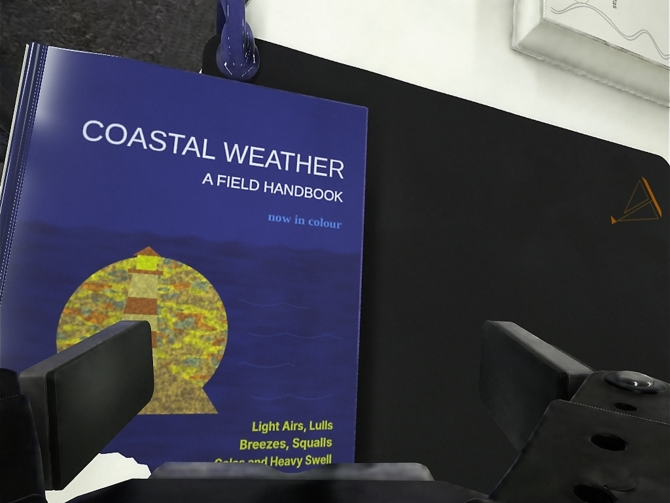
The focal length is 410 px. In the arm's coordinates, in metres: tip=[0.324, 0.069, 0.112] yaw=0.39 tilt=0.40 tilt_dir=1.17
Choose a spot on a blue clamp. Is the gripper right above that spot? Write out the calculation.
Blue clamp: pixel (236, 64)
Spot straight below the gripper: (268, 332)
Gap right in the picture ≈ -0.022 m
Gap up in the picture ≈ 0.172 m
Picture right, in the arm's axes = (cos(yaw), sin(yaw)) = (cos(0.39), sin(0.39)) = (0.925, 0.380)
Picture up, in the arm's axes = (-sin(yaw), cos(yaw)) = (-0.380, 0.925)
Move = gap right × picture right + gap up × picture up = -0.022 × (0.925, 0.380) + 0.172 × (-0.380, 0.925) = (-0.086, 0.151) m
New position = tip + move = (0.324, 0.069) + (-0.086, 0.151) = (0.238, 0.220) m
Length of the move = √((-0.086)² + 0.151²) = 0.174 m
Lined up (within 0.02 m)? 0.174 ≥ 0.02, so no
